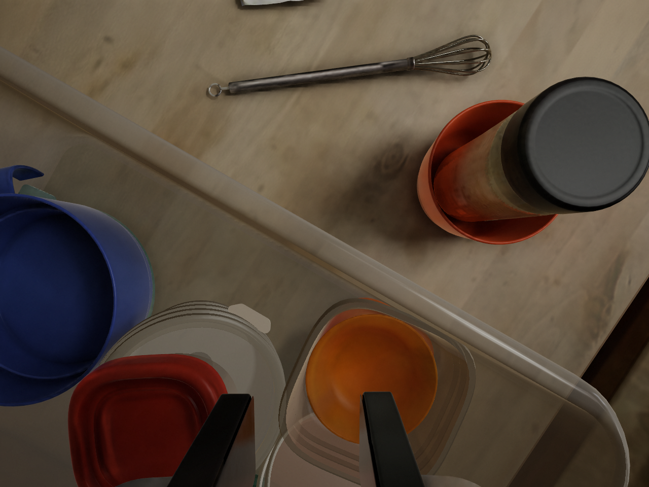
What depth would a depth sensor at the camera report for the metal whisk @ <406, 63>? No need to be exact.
about 23 cm
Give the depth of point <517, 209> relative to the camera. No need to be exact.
about 16 cm
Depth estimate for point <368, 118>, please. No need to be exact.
about 24 cm
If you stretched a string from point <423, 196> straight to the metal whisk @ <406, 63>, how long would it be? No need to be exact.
about 9 cm
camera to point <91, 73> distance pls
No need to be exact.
about 24 cm
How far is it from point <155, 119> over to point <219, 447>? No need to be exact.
about 23 cm
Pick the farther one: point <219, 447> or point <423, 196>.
point <423, 196>
